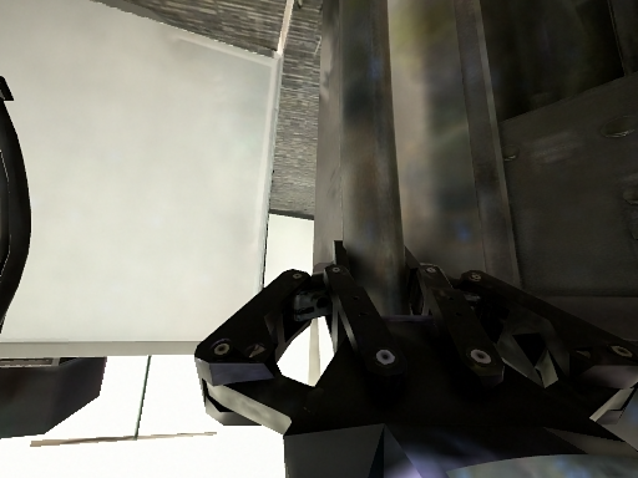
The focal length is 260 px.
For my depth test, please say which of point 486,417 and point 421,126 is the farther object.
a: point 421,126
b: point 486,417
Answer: a
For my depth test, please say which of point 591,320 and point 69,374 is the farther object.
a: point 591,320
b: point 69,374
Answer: b
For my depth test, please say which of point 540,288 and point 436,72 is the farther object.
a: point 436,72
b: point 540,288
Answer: a
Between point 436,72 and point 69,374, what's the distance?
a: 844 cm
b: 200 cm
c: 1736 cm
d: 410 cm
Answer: b
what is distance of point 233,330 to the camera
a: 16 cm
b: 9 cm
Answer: b
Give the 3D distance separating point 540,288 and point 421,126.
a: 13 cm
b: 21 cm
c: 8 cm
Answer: a
